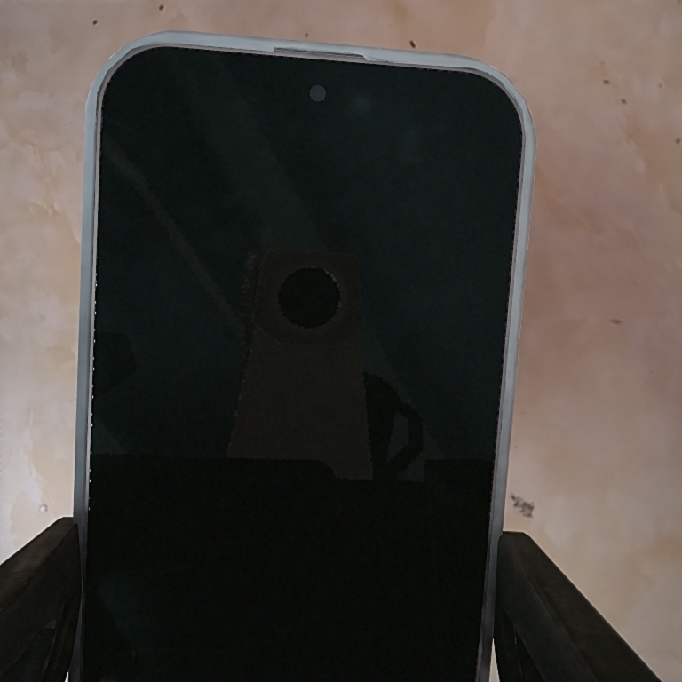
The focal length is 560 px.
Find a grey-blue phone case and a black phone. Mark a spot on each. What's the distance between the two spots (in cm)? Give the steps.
Grey-blue phone case: at (485, 661), depth ≈ 10.0 cm
Black phone: at (236, 220), depth ≈ 9.2 cm
Offset in the image plane ≈ 8.8 cm
Depth offset = 10.0 - 9.2 = 0.8 cm
Straight-line distance = √(offset in the image plane² + depth offset²) = √(8.8² + 0.8²) = 8.8 cm
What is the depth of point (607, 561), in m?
0.249
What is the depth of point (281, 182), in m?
0.092
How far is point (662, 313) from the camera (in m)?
0.252
